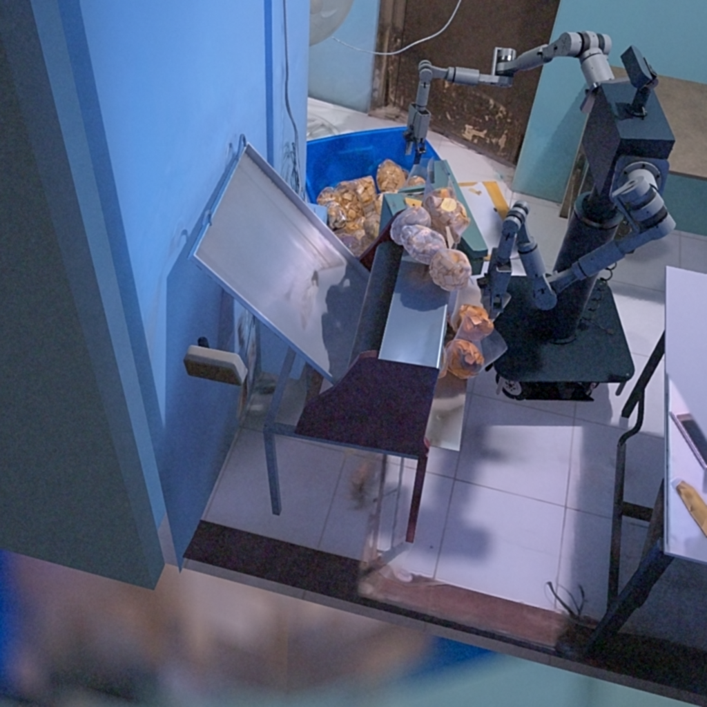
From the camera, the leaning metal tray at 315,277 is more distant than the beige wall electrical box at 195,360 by 0.46m.
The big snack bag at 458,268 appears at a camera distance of 2.19m.
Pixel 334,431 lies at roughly 2.46m from the camera.
